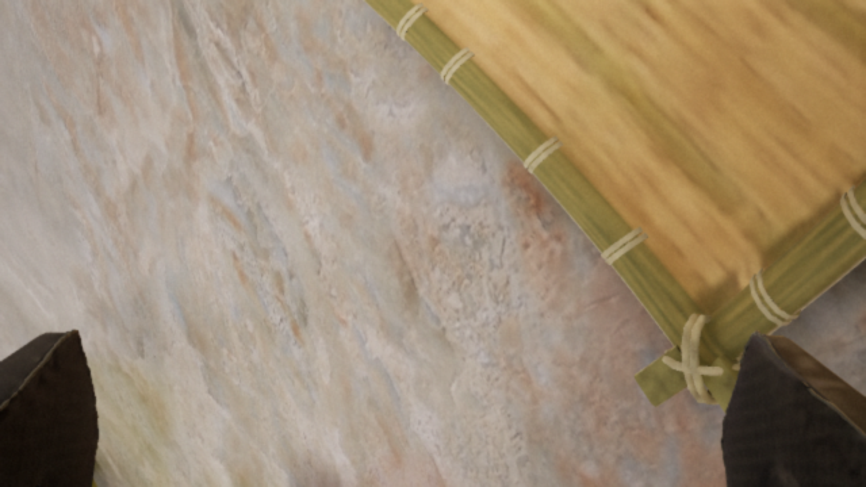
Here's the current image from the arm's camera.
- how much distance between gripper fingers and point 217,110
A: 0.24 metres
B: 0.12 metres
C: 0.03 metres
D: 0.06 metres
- A
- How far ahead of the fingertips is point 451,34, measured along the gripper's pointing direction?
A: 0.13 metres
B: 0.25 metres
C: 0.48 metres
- A
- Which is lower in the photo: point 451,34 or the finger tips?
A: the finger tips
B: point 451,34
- A
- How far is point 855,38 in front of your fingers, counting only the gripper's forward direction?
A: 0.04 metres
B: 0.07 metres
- B
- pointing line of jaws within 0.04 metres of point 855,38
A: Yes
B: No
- B
